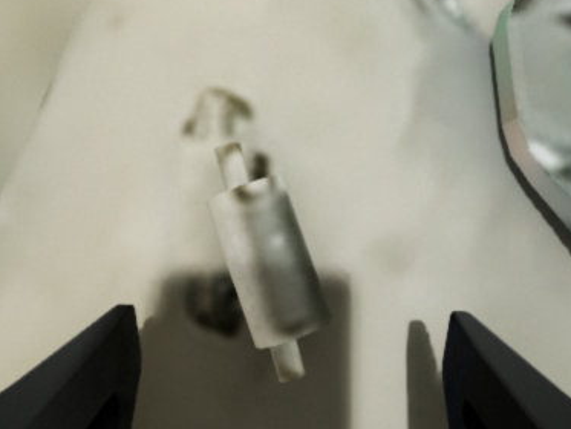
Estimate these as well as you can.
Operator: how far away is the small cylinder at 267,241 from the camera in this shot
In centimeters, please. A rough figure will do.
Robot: 13 cm
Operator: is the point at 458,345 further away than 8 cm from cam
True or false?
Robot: true
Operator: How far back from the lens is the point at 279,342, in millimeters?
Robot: 132 mm
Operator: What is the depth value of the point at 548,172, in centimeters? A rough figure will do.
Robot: 13 cm
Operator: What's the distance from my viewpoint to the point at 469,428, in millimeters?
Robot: 105 mm
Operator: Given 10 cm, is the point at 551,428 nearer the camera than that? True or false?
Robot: true
